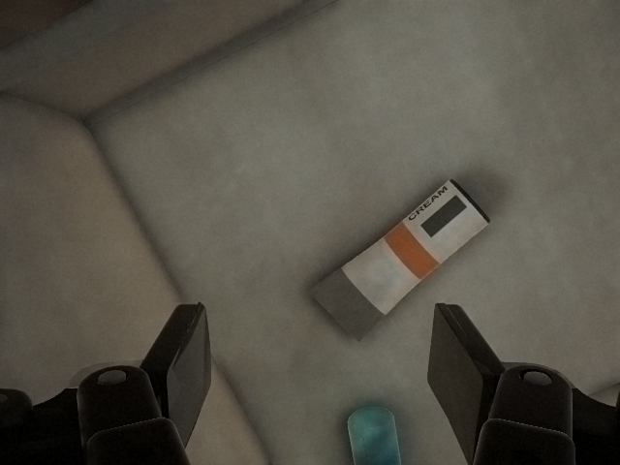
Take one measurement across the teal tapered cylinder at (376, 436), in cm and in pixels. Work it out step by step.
True size: about 2.6 cm
Edge pixels: (350, 440), (396, 434)
Size in the image = sqrt((396 - 350)^2 + (440 - 434)^2) = 46 px
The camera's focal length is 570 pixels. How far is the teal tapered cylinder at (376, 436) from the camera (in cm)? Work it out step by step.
Distance from the camera = focal length * true size / size in the image = 570 * 2.6 / 46 = 32.2 cm
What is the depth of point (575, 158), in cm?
30.4
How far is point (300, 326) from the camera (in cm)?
32.9
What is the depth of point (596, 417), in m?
0.096
